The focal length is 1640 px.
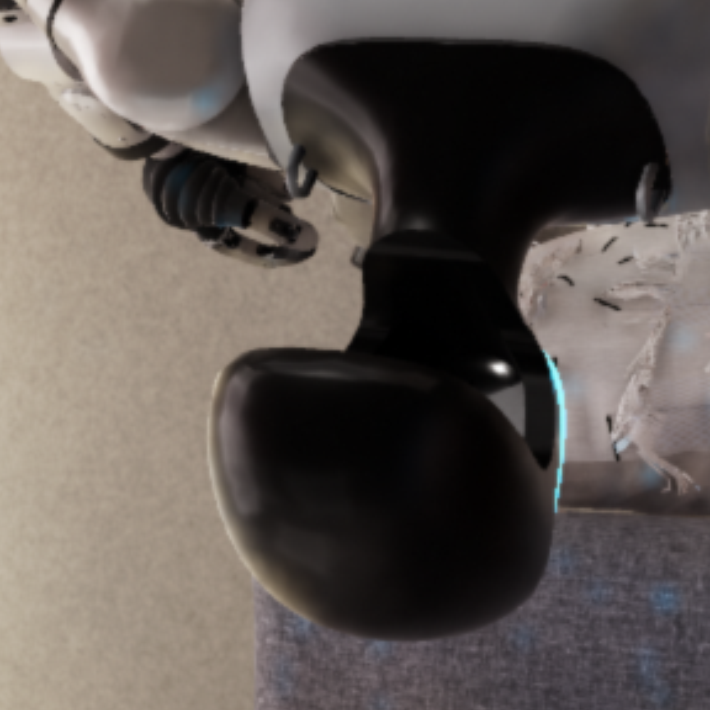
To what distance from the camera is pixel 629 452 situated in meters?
1.065

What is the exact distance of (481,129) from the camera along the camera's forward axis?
0.593 m

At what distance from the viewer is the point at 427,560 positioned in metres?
0.527

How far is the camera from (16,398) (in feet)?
5.329

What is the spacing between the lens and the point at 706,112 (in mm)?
593

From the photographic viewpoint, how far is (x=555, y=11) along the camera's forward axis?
1.943ft

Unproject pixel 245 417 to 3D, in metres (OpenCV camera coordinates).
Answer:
(-0.035, 0.020, 0.531)

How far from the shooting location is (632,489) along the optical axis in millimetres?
1082

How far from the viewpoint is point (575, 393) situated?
1076 mm

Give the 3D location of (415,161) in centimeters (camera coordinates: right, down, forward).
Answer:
(2.2, -7.1, 60.2)

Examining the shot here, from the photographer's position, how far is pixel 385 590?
0.533 m

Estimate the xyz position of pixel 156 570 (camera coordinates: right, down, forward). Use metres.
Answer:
(-0.190, 0.206, 1.578)

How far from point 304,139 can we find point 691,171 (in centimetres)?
15.5
